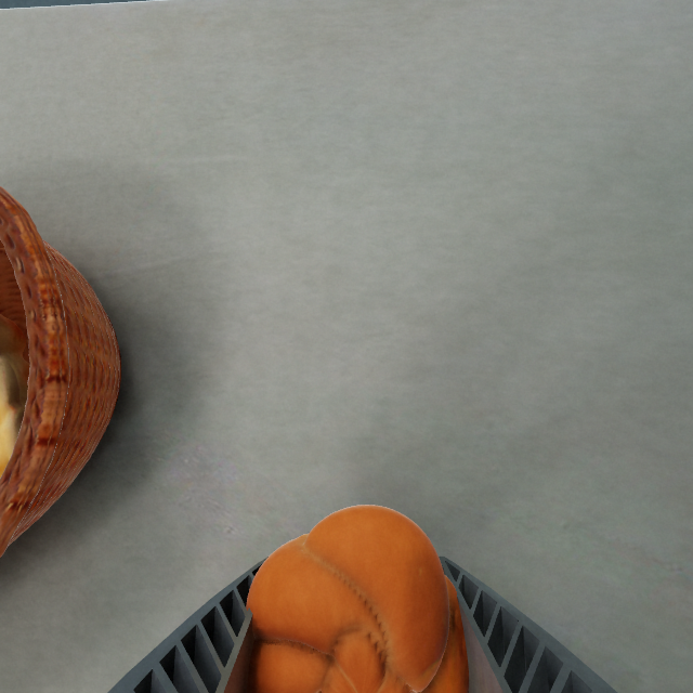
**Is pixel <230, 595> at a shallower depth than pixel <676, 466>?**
Yes

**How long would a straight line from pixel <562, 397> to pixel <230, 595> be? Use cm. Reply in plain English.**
It comes to 19.7 cm.

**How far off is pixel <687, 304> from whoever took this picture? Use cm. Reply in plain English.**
18.0 cm from the camera.

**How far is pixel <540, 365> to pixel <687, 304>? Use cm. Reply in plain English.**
Estimated: 10.0 cm.

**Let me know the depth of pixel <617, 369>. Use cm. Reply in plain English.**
Close to 17.6 cm.

